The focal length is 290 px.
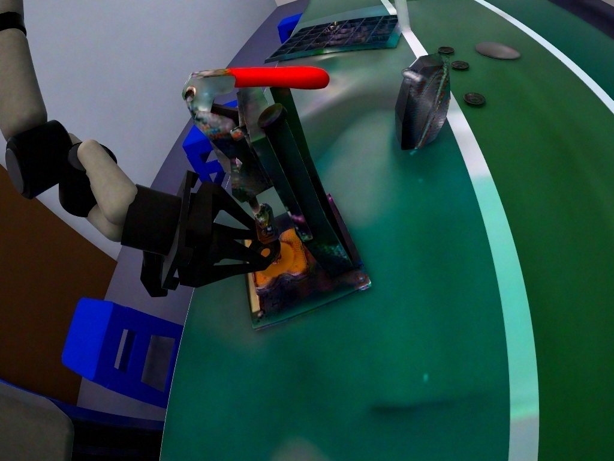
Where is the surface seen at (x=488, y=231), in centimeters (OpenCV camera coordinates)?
(20.2, 0.1, 27.7)

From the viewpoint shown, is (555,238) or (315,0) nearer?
(555,238)

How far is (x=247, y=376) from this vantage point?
280 mm

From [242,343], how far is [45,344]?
155.4 centimetres

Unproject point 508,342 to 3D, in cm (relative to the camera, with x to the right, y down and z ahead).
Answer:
(18.9, 10.5, 20.9)

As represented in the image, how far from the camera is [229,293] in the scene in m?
0.350

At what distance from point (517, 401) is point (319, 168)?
0.387 m

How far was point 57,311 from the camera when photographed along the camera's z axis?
1.107m

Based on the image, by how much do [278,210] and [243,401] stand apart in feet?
0.831

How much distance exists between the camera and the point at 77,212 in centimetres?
20.5

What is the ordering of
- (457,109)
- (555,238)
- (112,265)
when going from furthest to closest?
(112,265) → (457,109) → (555,238)

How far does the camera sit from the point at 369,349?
257 mm

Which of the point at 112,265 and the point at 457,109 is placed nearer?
the point at 457,109

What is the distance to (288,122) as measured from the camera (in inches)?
9.76

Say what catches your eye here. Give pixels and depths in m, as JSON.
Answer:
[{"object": "blue stool", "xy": [99, 321], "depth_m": 0.694}, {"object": "red-handled hand press", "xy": [308, 233], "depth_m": 0.232}]

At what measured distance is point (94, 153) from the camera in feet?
0.619

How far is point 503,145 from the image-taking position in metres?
0.334

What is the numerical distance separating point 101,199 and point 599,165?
60.0 cm
